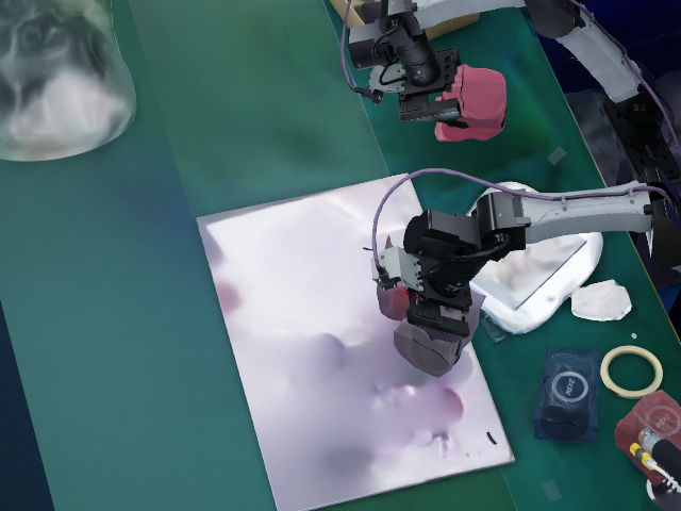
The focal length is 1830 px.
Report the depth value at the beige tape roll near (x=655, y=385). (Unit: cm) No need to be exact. around 289 centimeters
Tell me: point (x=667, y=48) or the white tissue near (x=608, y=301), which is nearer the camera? the white tissue near (x=608, y=301)
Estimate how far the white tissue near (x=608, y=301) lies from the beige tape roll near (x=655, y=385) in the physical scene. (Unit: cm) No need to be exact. around 17 centimeters
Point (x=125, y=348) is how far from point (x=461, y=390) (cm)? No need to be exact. around 54 centimeters
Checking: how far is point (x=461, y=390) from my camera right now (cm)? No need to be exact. around 288 centimeters
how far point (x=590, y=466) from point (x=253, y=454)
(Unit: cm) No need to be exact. around 52 centimeters
